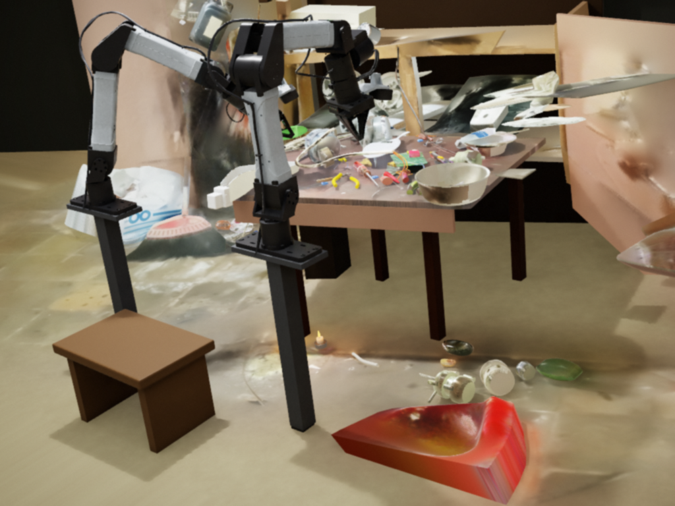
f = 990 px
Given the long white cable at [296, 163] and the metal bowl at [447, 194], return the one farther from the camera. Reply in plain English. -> Depth comparison of the long white cable at [296, 163] and the metal bowl at [447, 194]: the farther is the long white cable.
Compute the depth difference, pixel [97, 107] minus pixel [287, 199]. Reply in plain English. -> Taking pixel [287, 199] as the reference, pixel [97, 107] is farther away by 0.35 m.
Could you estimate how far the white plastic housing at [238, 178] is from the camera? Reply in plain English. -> The distance between the lens and the white plastic housing at [238, 178] is 2.42 m.
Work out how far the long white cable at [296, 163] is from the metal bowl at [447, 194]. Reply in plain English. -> The distance from the long white cable at [296, 163] to the metal bowl at [447, 194] is 0.51 m.
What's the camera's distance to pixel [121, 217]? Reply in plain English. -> In camera coordinates, pixel [121, 217] has a depth of 2.40 m.
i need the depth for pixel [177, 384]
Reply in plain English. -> The estimated depth of pixel [177, 384] from the camera is 2.25 m.
